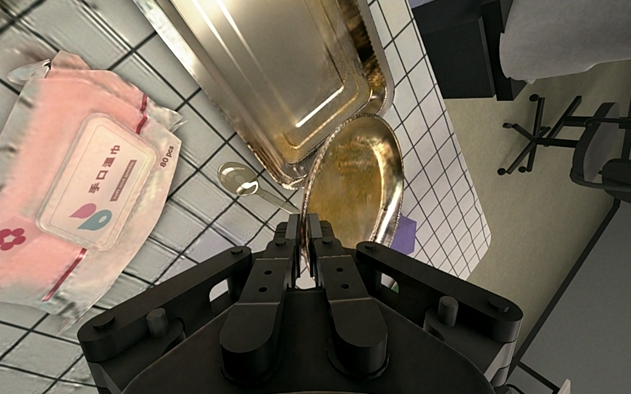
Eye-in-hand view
* **the clear grey spoon located at (239, 174) observed depth:** 27 centimeters
* **point (531, 57) farther than point (231, 26) by:** 17 centimeters
* **distance between point (551, 73) and the clear grey spoon located at (239, 174):** 51 centimeters
* **point (169, 151) distance to camera:** 22 centimeters
* **depth of point (363, 192):** 22 centimeters
* **point (268, 315) camera range:** 6 centimeters
* **range to point (551, 73):** 42 centimeters
